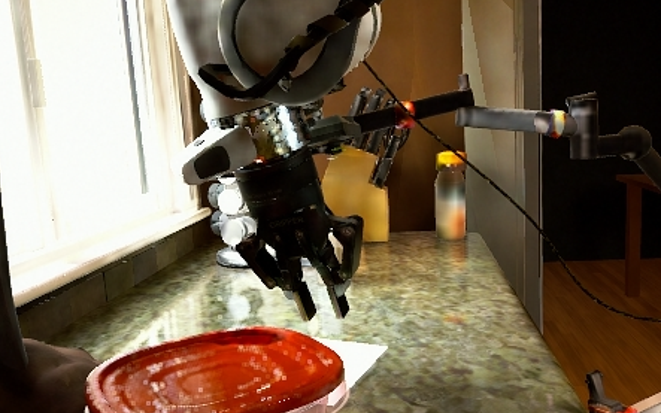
For this image, determine the depth of the bottle at column 448, row 225.
A) 1.8 m
B) 2.6 m
C) 1.3 m
D) 0.9 m
=> C) 1.3 m
Need depth of the red lid at column 230, row 363 from the camera.
A) 0.5 m
B) 0.8 m
C) 0.2 m
D) 0.1 m
=> A) 0.5 m
Is it the point at column 196, row 105 or the point at column 393, row 300 that's farther from the camera?
A) the point at column 196, row 105
B) the point at column 393, row 300
=> A) the point at column 196, row 105
I want to know how far the point at column 209, row 148 is from the camera.
A) 1.1 m
B) 0.8 m
C) 1.6 m
D) 0.5 m
=> D) 0.5 m
Find the depth of the point at column 242, row 29.
A) 0.9 m
B) 0.4 m
=> B) 0.4 m
Can you tell how far the point at column 405, row 200 is from the camera?
A) 0.3 m
B) 0.7 m
C) 1.4 m
D) 0.1 m
=> C) 1.4 m
Estimate how far the bottle at column 448, row 225 lies from the red lid at column 230, row 363 in the physical scene.
A) 0.6 m
B) 0.9 m
=> B) 0.9 m
How far from the point at column 393, row 300 is the point at column 336, row 197?
A) 0.2 m
B) 0.5 m
C) 0.3 m
D) 0.1 m
=> B) 0.5 m
